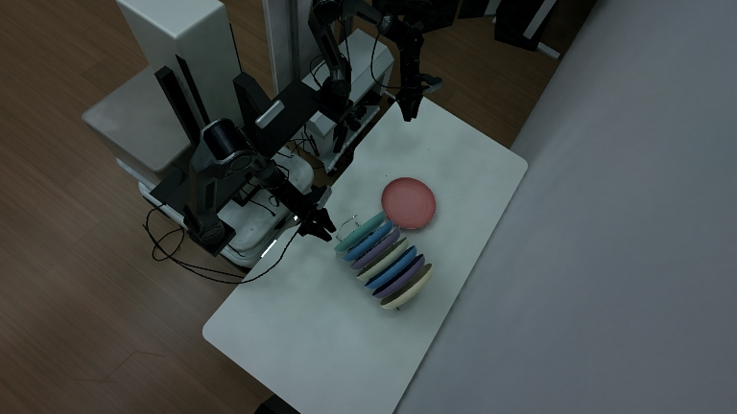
Input: How far do you reckon the pink plate at pixel (399, 203) is from pixel (15, 171)? Give it in millimeters.
Output: 2053 millimetres.
Input: Which one is more in the foreground, pixel (612, 265) or the green plate at pixel (359, 233)?
Output: Pixel (612, 265).
Input: Give the depth of the purple plate at pixel (385, 242) relative to the camera. Give it in millimeters.
Output: 1049 millimetres.
Input: What's the length of the vector from the green plate at pixel (359, 233) to pixel (64, 198)? Give it in millimeters.
Output: 1764 millimetres.
